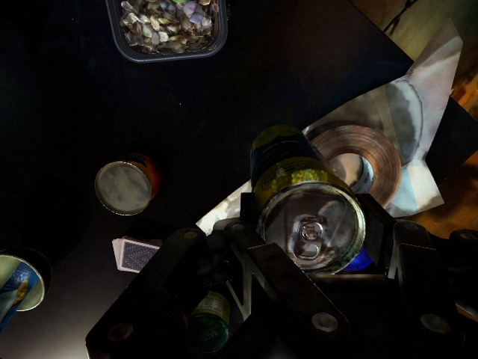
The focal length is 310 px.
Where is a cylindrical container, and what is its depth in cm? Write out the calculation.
Pixel: (150, 165)
Edge pixels: (105, 206), (153, 158)
Span in the image = sqrt((153 - 105)^2 + (206 - 158)^2) = 68 px
True span: about 10.2 cm
Depth = focal length * true span / span in the image = 310 * 10.2 / 68 = 46.5 cm
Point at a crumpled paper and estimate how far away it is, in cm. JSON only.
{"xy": [386, 107], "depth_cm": 44.9}
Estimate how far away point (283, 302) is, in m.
0.078
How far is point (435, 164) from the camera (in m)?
0.480
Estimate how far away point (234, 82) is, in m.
0.454
